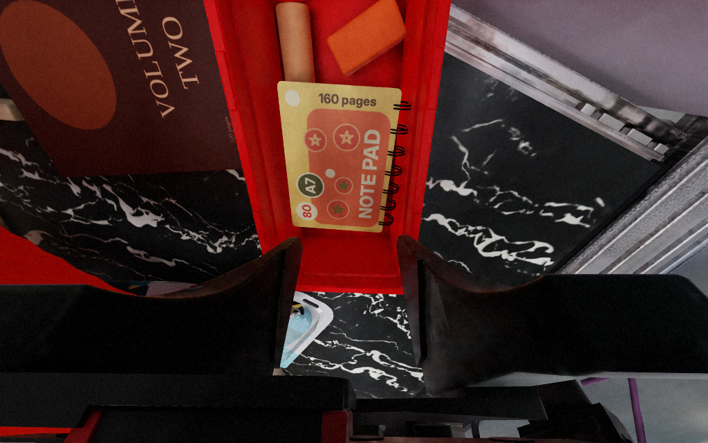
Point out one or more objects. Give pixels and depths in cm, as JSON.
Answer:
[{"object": "spiral notepad", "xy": [323, 148], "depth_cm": 16.9}, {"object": "orange block", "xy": [377, 40], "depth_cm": 14.7}, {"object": "tan cylinder", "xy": [296, 71], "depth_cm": 16.7}]

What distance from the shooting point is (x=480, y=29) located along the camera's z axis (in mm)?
178

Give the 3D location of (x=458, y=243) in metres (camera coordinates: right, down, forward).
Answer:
(0.107, 0.023, 0.253)

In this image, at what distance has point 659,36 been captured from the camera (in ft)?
0.40

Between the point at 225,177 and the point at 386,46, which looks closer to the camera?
the point at 386,46

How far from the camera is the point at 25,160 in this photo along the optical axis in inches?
9.20

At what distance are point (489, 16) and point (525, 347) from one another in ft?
0.83

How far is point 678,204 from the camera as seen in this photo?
225mm

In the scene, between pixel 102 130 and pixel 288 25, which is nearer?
pixel 288 25

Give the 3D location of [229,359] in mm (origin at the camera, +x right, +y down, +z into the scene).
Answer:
(-39, 43, 78)

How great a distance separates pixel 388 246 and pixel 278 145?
131mm

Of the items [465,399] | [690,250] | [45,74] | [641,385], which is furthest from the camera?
[641,385]

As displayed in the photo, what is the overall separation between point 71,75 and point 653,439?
0.89 meters

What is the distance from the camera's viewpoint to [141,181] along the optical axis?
0.781 feet

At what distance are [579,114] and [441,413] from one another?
0.25 metres

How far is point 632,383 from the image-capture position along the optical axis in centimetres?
25.6

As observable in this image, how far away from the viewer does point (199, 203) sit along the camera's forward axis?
0.25m

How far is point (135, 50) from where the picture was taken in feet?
0.54
